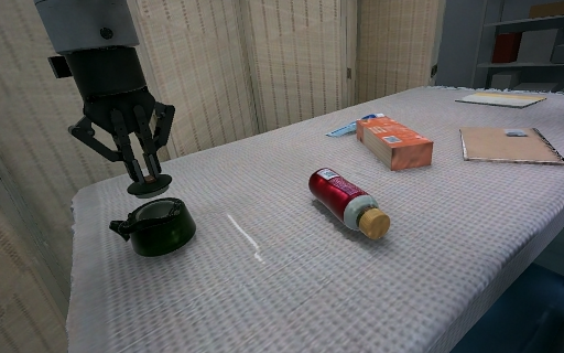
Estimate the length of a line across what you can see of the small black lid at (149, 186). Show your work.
Real size ≈ 5.7 cm
Edges: (133, 195), (170, 176)
Apparent size = √((170 - 133)² + (195 - 176)²) = 42 px
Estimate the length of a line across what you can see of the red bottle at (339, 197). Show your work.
Real size ≈ 5.3 cm
Edges: (329, 209), (352, 183)
Apparent size = √((352 - 329)² + (209 - 183)²) = 35 px
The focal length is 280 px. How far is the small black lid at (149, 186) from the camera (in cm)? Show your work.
Distance = focal length × real size / apparent size = 280 × 5.7 / 42 = 38.0 cm
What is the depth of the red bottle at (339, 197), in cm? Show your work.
Distance = focal length × real size / apparent size = 280 × 5.3 / 35 = 42.4 cm
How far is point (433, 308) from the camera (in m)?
0.287
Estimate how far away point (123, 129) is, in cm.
35.2
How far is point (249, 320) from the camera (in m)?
0.300
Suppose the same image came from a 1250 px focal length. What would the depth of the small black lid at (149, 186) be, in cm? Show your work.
Distance = focal length × real size / apparent size = 1250 × 5.7 / 42 = 169.6 cm
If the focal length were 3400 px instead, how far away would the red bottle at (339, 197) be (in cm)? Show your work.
Distance = focal length × real size / apparent size = 3400 × 5.3 / 35 = 514.9 cm
